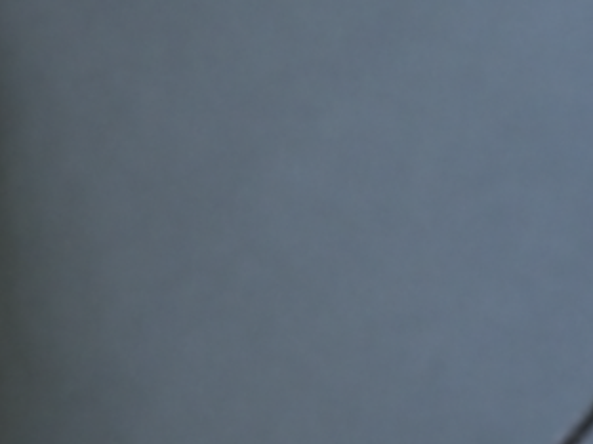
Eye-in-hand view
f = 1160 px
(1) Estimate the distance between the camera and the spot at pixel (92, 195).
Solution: About 9.0in.
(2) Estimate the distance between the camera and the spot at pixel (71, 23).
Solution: About 8.8in.
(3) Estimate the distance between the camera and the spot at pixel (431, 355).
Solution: About 8.5in.
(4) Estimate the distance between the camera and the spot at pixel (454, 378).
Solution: About 8.5in.
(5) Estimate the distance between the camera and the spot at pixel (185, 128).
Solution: About 8.7in.
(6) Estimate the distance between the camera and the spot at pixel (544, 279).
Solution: About 8.2in.
